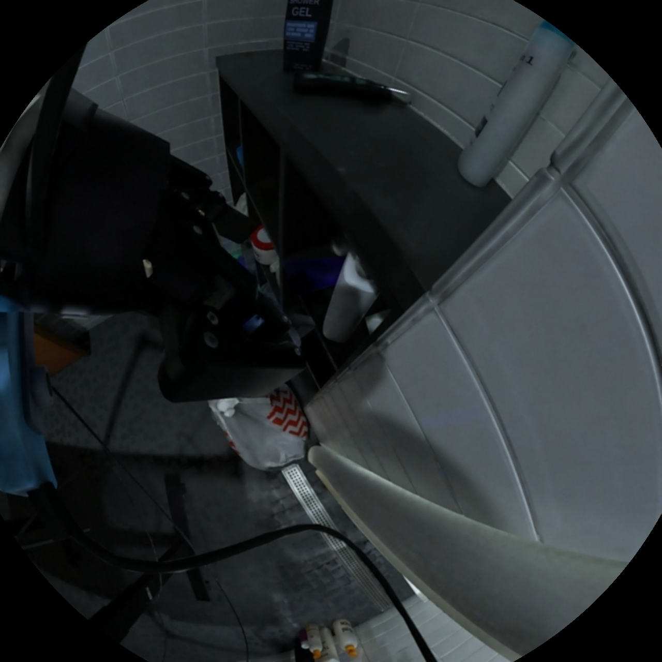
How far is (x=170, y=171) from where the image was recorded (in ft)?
0.375

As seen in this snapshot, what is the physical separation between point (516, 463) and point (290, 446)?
877 mm

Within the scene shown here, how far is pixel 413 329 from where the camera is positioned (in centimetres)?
12.8

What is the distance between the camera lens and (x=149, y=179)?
0.054 m

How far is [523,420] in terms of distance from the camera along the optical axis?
0.077 m

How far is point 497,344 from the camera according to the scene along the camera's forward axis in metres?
0.081

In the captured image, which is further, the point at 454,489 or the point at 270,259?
the point at 270,259

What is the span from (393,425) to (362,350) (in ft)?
0.371

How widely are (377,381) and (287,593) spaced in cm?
118.4

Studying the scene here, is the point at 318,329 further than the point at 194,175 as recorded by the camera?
Yes

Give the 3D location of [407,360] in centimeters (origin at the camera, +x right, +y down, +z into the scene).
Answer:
(4.4, 1.7, 14.5)

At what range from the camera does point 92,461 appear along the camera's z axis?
717 mm

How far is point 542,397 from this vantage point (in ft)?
0.218

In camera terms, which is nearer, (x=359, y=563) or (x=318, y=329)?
(x=318, y=329)

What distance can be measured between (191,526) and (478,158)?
130.6 cm

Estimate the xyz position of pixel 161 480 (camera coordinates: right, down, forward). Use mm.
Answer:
(-689, 605, 777)

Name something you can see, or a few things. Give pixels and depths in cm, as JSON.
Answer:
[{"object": "white bottle", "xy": [497, 147], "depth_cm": 16.5}, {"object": "black tube", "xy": [301, 79], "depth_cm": 23.3}]

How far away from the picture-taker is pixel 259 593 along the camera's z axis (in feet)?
2.168
